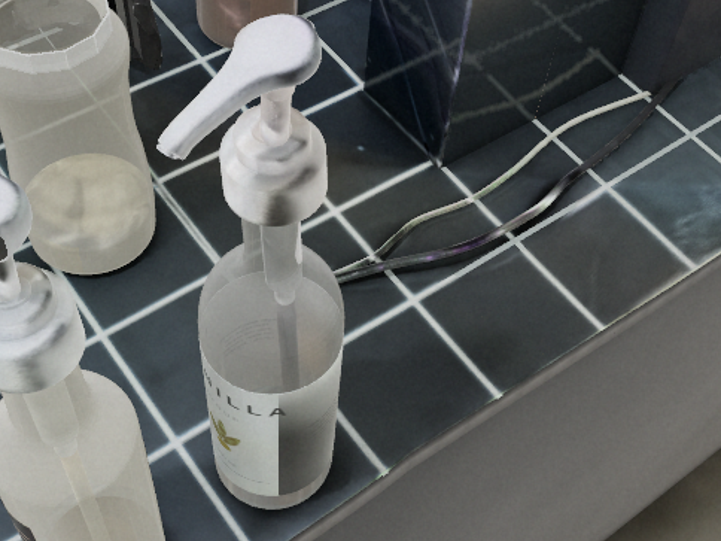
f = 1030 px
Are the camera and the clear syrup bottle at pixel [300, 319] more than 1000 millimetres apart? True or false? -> False
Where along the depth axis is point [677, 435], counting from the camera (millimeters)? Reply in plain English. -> From the lens, point [677, 435] is about 1394 millimetres away.
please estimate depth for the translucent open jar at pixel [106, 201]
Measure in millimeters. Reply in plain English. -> The distance from the camera to the translucent open jar at pixel [106, 201] is 686 millimetres.
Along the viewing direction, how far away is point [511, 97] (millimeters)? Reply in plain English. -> The picture puts point [511, 97] at a depth of 815 millimetres.
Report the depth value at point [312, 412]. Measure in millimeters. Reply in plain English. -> From the viewpoint of this photo, point [312, 412] is 555 millimetres away.
